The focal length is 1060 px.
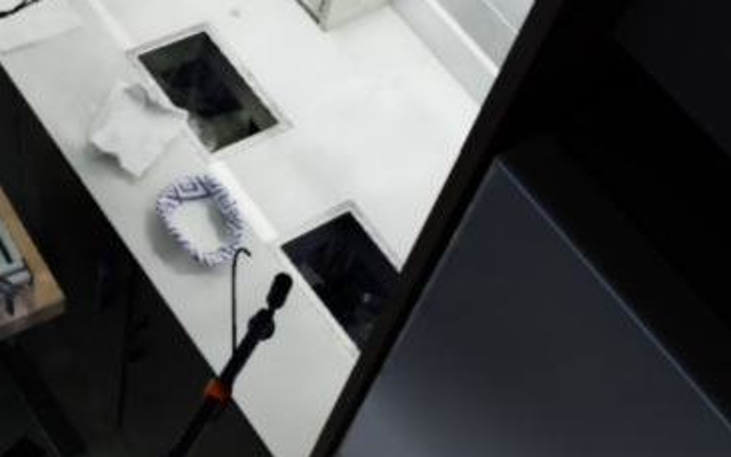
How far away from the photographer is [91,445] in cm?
241.4

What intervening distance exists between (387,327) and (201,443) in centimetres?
86.9

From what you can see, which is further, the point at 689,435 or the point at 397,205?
the point at 397,205

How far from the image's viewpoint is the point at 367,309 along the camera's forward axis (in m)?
2.200

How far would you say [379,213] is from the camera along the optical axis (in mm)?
1878

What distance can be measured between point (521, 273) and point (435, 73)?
1291 mm

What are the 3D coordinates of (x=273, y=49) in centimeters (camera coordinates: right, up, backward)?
(-17.7, 34.4, -203.2)

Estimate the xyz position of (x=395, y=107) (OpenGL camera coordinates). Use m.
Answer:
(0.057, 0.231, -2.021)

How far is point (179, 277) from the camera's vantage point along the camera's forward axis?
1719 mm

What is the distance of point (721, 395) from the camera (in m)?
0.739

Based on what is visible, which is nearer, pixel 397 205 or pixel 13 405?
pixel 397 205

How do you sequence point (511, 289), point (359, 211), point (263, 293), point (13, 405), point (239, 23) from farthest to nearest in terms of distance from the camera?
1. point (13, 405)
2. point (239, 23)
3. point (359, 211)
4. point (263, 293)
5. point (511, 289)

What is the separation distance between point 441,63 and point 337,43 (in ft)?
0.692

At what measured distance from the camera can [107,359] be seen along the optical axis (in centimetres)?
215.7

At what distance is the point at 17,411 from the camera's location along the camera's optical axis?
2418 mm

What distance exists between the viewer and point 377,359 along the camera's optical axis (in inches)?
47.18

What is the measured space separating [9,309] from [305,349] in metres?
0.485

